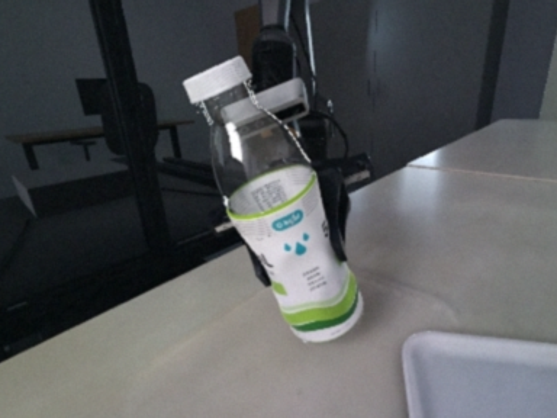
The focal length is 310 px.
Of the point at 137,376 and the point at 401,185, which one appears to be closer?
the point at 137,376

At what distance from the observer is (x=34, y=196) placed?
708 mm

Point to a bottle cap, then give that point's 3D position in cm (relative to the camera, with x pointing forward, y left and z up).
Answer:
[197,83], at (17.8, 4.5, 7.0)

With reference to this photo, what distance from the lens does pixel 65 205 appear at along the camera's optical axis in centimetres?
75.2

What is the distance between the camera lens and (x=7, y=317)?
1.336 ft

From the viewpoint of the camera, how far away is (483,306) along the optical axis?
0.32 m

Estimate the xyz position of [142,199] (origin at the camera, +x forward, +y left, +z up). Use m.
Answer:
(0.483, 0.203, 0.014)

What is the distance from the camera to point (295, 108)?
25.7 cm

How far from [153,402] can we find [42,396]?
0.10 m

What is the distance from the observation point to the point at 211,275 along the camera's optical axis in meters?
0.42

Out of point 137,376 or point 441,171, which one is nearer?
point 137,376

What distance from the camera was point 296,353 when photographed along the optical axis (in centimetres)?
28.5

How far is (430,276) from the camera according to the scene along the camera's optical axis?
38.1cm

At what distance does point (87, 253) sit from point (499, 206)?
74.0 centimetres

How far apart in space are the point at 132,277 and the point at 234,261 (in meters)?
0.17

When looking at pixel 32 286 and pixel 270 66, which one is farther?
pixel 32 286

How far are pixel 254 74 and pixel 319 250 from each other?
0.26 metres

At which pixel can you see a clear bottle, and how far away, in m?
[279,193], 0.194 m

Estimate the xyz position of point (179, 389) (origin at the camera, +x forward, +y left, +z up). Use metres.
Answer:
(0.260, 0.080, -0.147)
